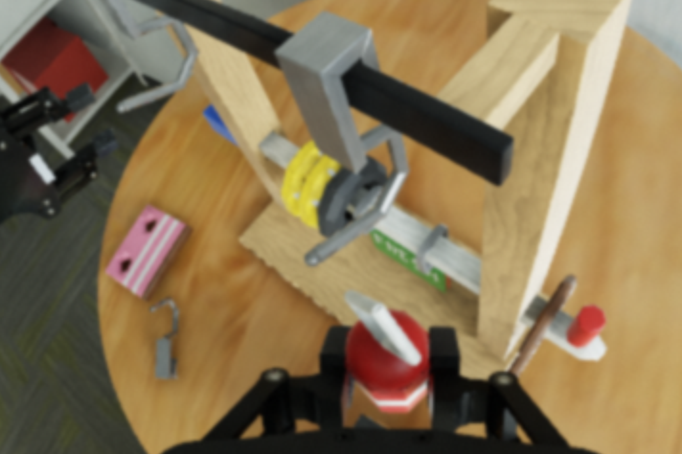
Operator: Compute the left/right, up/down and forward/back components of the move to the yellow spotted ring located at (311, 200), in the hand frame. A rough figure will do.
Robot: left 5 centimetres, then up 1 centimetre, then forward 14 centimetres
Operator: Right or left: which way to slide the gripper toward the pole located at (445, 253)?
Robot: right
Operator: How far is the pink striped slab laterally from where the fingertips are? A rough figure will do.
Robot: left 21 centimetres
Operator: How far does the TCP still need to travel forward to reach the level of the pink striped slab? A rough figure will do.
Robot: 24 centimetres
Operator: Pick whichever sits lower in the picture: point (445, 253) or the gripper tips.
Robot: the gripper tips
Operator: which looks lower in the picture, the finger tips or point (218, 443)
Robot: point (218, 443)
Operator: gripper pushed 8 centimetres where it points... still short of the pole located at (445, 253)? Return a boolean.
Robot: true
